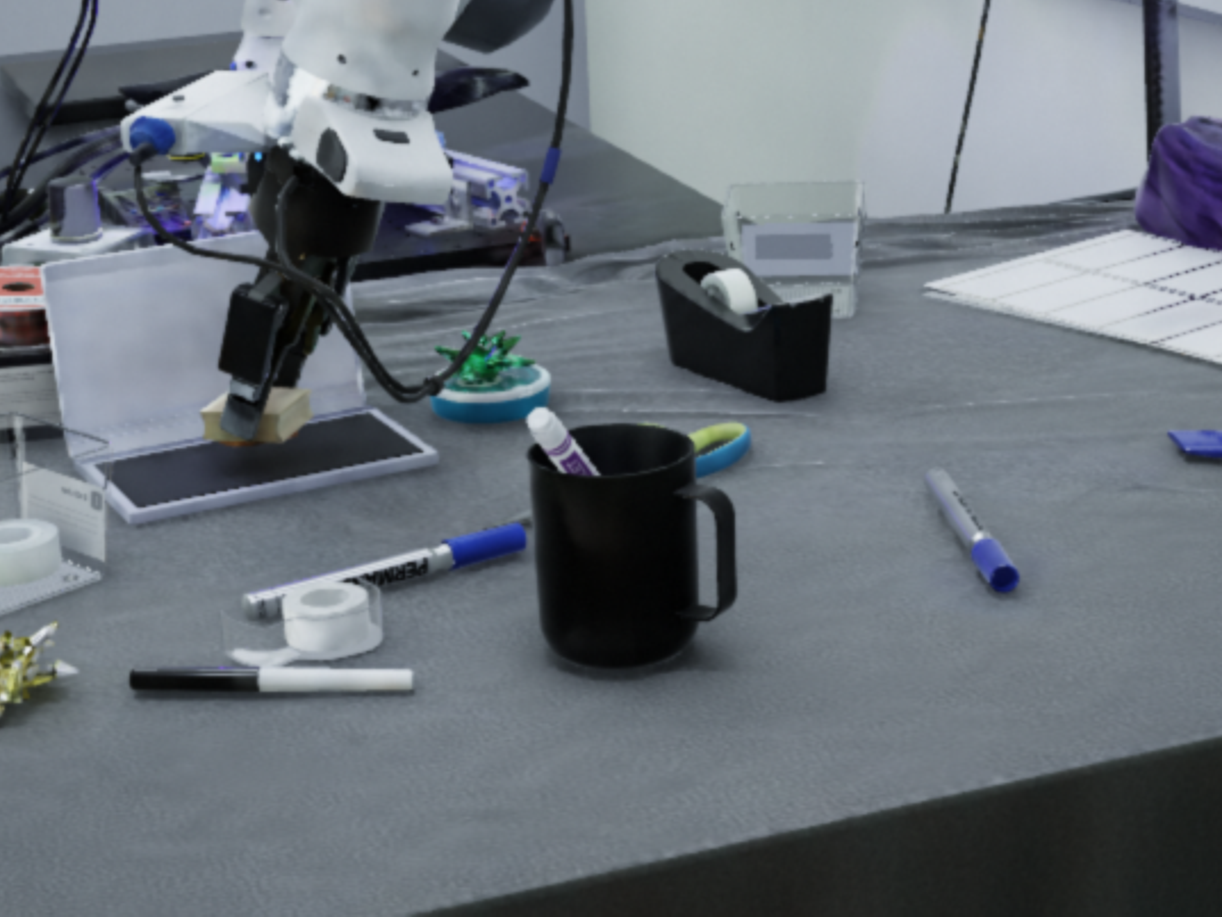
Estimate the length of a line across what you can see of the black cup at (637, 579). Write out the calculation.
Actual size ~ 12.5 cm
Opposite edges: (625, 423), (644, 666)
Size in the image = sqrt((644 - 625)**2 + (666 - 423)**2) = 244 px
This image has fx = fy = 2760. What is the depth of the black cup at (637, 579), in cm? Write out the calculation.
Depth = focal length * actual size / size in the image = 2760 * 12.5 / 244 = 141.4 cm
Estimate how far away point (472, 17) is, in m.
1.62
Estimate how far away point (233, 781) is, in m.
1.25
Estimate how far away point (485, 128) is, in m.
2.58
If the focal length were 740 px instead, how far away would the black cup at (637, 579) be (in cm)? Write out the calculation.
Depth = focal length * actual size / size in the image = 740 * 12.5 / 244 = 37.9 cm
